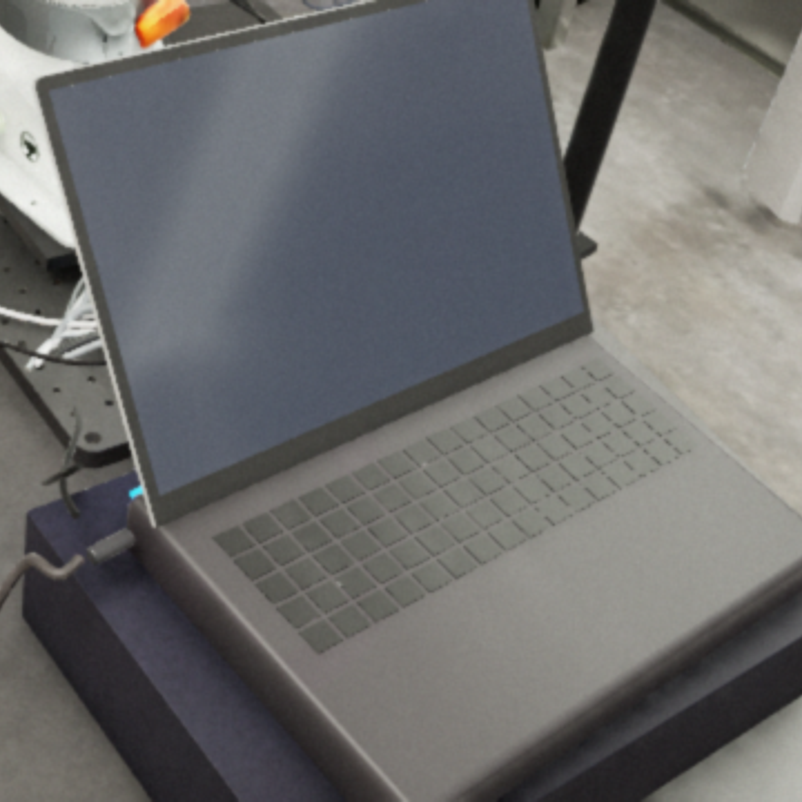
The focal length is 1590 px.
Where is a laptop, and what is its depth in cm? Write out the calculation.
Location: (313, 404)
Edge pixels: (180, 42), (568, 750)
Span in pixels = sqrt((568 - 180)**2 + (750 - 42)**2) = 807 px
Physical span ~ 41.8 cm
Depth = focal length * physical span / span in pixels = 1590 * 41.8 / 807 = 82.4 cm
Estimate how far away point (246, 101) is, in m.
0.85
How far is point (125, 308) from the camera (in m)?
0.82
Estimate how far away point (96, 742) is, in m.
0.89
